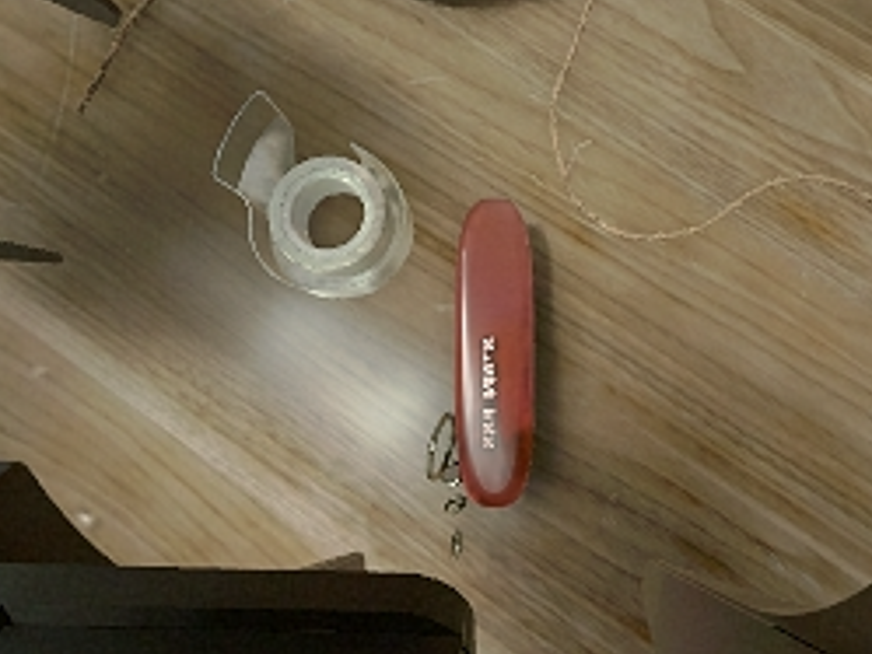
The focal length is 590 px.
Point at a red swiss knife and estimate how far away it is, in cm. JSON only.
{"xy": [499, 456], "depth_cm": 20.2}
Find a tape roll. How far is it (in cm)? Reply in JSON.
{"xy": [246, 166], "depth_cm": 24.2}
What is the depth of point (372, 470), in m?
0.231
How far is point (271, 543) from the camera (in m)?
0.227
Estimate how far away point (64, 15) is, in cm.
25.1
